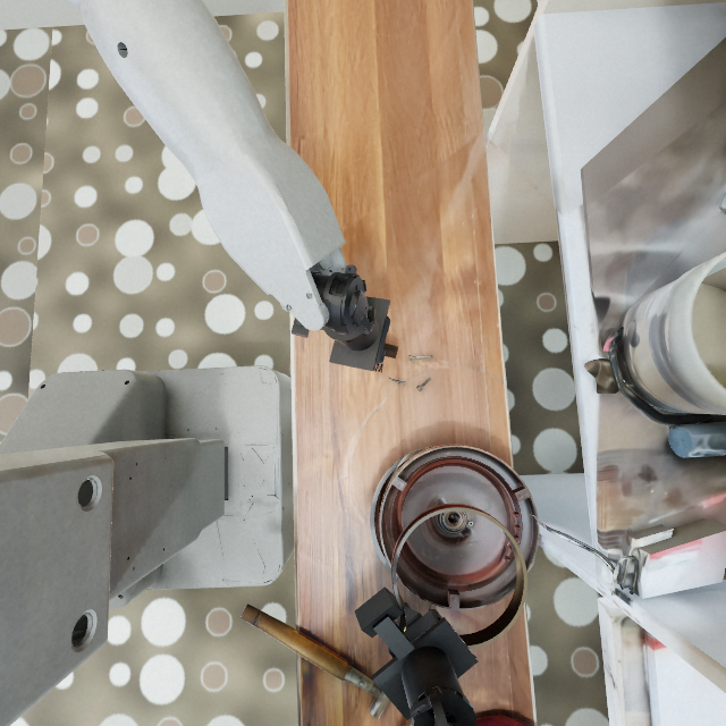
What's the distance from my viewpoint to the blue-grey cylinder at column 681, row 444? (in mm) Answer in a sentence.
I'd say 426mm.
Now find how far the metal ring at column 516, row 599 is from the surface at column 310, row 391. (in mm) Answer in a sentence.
My estimate is 431mm.
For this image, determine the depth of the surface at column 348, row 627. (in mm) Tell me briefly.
About 644mm.
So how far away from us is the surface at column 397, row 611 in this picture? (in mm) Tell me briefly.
Close to 427mm.
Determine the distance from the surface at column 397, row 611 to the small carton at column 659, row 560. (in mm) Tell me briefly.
About 269mm.
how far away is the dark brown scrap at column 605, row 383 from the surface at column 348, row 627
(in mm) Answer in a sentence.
That's roughly 539mm.
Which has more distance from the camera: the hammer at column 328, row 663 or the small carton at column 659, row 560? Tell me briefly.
Farther: the hammer
